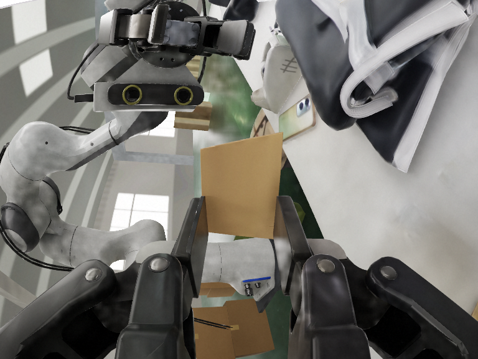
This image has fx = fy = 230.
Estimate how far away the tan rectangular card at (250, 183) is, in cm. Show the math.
True size ≈ 3.2 cm
Edges: (201, 180), (279, 185)
Apparent size = √((279 − 201)² + (185 − 180)²) = 78 px
Distance from the camera = focal length × true size ÷ apparent size = 230 × 3.2 ÷ 78 = 9.4 cm
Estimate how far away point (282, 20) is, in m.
0.38
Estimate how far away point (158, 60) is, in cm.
20.2
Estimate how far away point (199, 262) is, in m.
0.08
